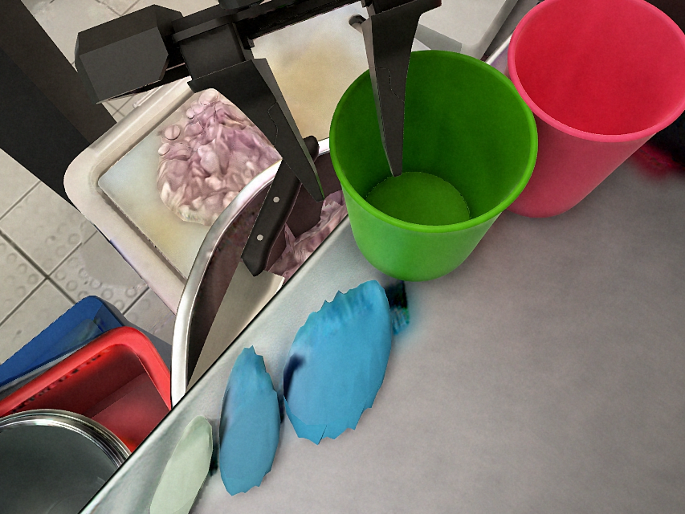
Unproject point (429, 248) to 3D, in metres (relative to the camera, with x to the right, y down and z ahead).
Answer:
(0.044, -0.004, 0.285)

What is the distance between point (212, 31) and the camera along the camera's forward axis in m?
0.223

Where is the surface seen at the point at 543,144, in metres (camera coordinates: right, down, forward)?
(0.102, -0.057, 0.287)

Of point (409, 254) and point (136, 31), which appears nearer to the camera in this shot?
point (136, 31)

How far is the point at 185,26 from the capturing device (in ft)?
0.778

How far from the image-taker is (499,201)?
299mm

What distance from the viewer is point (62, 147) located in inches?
39.61

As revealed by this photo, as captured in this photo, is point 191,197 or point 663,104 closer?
point 663,104

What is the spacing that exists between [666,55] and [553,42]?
5.7 cm

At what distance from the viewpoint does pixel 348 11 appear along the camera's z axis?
2.164 feet

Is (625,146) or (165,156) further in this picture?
(165,156)

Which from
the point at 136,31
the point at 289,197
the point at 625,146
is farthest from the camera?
the point at 289,197

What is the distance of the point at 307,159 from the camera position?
0.254m

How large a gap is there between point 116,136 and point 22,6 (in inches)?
16.51

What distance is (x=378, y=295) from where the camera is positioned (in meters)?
0.346

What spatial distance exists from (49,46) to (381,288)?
0.866 meters

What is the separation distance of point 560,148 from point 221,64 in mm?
169

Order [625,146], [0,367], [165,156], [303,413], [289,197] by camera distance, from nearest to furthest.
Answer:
[625,146], [303,413], [289,197], [165,156], [0,367]

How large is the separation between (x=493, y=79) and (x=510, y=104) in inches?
0.60

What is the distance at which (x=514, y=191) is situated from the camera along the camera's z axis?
257 millimetres

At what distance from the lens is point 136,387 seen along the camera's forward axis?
1.976 ft

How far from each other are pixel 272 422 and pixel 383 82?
201 mm

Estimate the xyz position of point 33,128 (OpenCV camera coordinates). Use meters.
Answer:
(-0.527, -0.220, 0.938)
